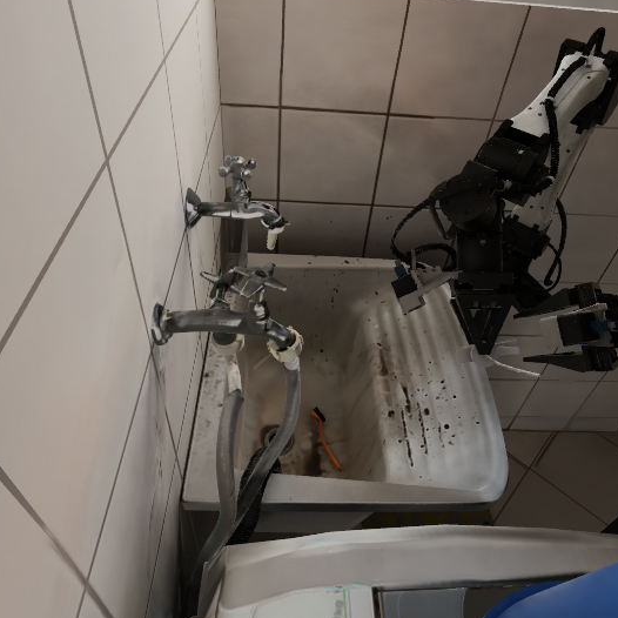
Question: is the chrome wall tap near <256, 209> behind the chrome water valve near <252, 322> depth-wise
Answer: Yes

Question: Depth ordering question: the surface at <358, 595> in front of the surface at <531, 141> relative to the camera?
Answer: Yes

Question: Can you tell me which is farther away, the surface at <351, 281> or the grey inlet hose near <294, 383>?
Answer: surface at <351, 281>

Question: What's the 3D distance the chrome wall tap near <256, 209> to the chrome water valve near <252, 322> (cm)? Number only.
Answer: 20.9

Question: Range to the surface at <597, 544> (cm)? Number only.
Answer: 54.0

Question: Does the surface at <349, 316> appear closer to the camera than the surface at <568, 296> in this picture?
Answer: No

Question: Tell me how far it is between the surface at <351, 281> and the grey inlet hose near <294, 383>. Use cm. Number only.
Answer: 52.9

